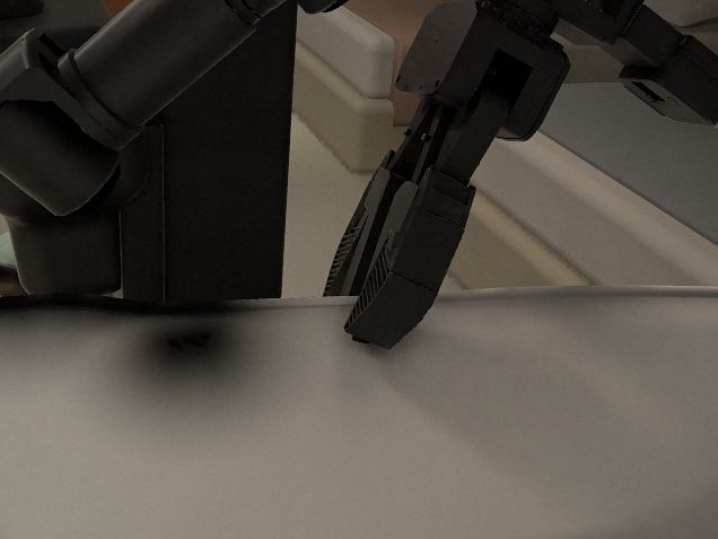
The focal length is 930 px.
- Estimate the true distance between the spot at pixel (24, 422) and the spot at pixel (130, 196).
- about 62.5 cm
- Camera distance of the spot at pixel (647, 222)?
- about 219.7 cm
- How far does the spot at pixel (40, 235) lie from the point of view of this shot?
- about 102.5 cm
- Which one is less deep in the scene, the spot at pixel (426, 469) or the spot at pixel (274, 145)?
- the spot at pixel (426, 469)
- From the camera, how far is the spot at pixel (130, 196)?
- about 101.2 cm
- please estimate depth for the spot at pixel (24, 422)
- about 41.3 cm
